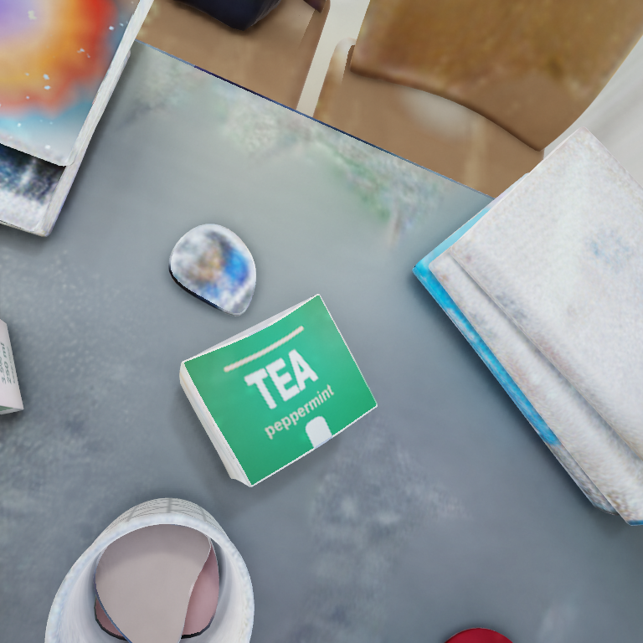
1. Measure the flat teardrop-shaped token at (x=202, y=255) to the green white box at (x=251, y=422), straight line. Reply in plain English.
The segment joining the flat teardrop-shaped token at (x=202, y=255) and the green white box at (x=251, y=422) has a length of 0.141 m.
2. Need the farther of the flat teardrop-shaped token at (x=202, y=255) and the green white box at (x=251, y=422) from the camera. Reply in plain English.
In this photo, of the flat teardrop-shaped token at (x=202, y=255) and the green white box at (x=251, y=422), the more distant one is the flat teardrop-shaped token.
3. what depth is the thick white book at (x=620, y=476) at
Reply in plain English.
The thick white book at (x=620, y=476) is at a depth of 0.324 m.
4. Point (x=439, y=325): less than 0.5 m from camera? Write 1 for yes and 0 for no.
1
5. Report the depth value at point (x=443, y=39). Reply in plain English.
The distance from the camera to point (x=443, y=39) is 0.769 m.
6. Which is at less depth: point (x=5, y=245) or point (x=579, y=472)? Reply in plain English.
Looking at point (x=5, y=245) and point (x=579, y=472), the camera sits closer to point (x=5, y=245).
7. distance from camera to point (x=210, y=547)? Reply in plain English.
The camera depth at point (x=210, y=547) is 0.255 m.
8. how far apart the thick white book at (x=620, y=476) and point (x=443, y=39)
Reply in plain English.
The estimated distance from point (x=443, y=39) to the thick white book at (x=620, y=476) is 0.717 m.
